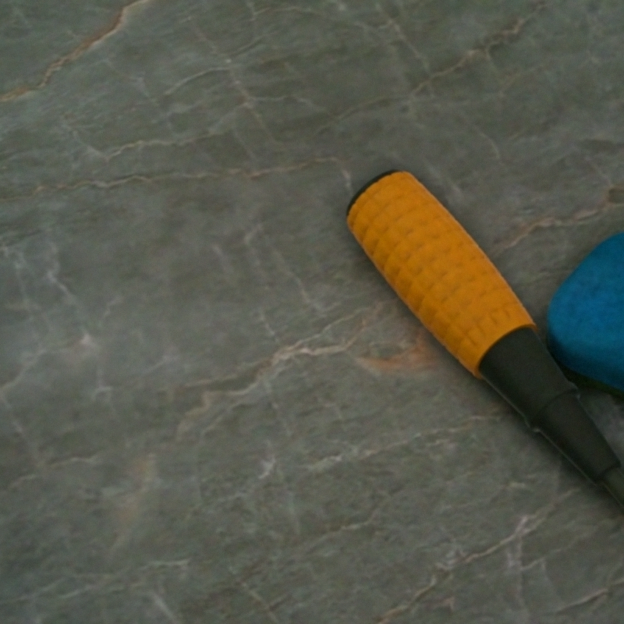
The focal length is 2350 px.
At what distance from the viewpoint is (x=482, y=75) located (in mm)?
622

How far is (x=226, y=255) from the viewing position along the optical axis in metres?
0.595

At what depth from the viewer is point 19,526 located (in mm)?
556

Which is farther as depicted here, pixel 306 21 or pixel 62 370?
pixel 306 21

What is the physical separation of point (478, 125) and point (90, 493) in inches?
5.63

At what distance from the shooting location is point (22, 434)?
0.570 m

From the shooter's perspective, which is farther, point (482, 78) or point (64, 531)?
point (482, 78)

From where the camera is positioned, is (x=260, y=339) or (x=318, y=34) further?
(x=318, y=34)

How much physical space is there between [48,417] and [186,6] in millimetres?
132

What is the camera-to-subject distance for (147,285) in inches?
23.30

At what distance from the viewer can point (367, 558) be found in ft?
1.791

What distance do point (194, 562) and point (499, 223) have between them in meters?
0.120

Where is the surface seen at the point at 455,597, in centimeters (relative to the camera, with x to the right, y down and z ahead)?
(3.3, 6.5, 53.9)

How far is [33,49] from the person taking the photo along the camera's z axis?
25.05 inches

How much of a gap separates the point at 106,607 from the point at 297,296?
0.095 m

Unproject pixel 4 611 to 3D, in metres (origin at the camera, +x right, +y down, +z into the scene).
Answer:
(-0.071, 0.069, 0.544)

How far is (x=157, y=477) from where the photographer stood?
56.1 centimetres
